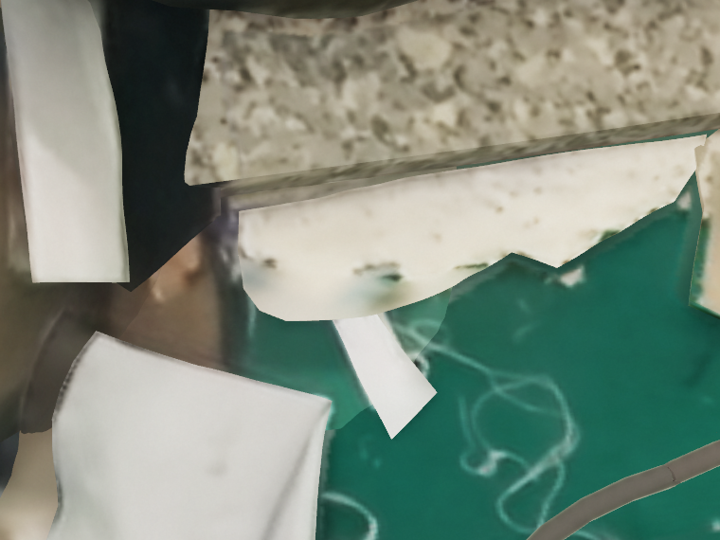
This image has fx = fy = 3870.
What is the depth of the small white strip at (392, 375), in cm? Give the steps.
Real size ≈ 4.0 cm
Edges: (360, 317), (414, 415)
Apparent size = √((414 - 360)² + (415 - 317)²) = 112 px
Depth = focal length · real size / apparent size = 3870 · 4.0 / 112 = 138.2 cm
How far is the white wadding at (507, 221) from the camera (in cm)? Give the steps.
Real size ≈ 16.1 cm
Edges: (241, 276), (683, 186)
Apparent size = √((683 - 241)² + (276 - 186)²) = 451 px
Depth = focal length · real size / apparent size = 3870 · 16.1 / 451 = 138.2 cm
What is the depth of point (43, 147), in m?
1.33
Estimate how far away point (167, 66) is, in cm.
136.8
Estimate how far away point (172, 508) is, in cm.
132.9
